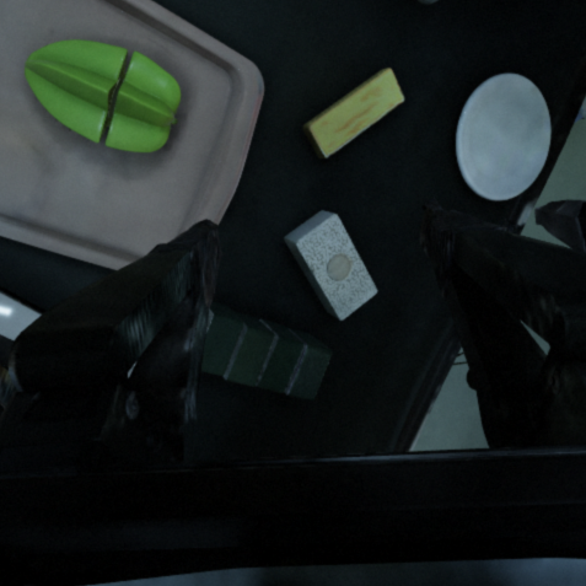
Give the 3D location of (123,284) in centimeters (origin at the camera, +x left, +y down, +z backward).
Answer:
(3.9, -0.2, -10.7)

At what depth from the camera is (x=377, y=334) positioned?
0.380 metres

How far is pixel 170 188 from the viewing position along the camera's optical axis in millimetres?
282

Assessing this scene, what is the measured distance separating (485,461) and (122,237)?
0.255 meters

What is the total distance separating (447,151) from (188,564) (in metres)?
0.347

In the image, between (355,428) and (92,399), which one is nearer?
(92,399)

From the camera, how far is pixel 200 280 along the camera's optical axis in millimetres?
137

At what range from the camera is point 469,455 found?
74mm

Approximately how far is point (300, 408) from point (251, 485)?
0.306 metres

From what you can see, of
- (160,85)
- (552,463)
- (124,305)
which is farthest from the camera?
(160,85)

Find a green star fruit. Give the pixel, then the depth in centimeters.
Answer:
(143, 96), 22.6 centimeters

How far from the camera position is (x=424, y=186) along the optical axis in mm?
360

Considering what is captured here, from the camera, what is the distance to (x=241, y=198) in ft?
0.999

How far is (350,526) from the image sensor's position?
2.70 inches

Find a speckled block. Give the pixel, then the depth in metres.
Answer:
[351,290], 0.333 metres

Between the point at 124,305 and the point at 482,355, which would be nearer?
the point at 124,305

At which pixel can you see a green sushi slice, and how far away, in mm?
[308,365], 315 mm

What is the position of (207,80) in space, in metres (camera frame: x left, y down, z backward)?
(0.053, -0.130, -0.273)

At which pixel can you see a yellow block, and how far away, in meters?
(366,107), 0.311 meters

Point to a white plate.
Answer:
(493, 162)

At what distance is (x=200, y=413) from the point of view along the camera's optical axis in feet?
1.103

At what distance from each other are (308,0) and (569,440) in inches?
11.73
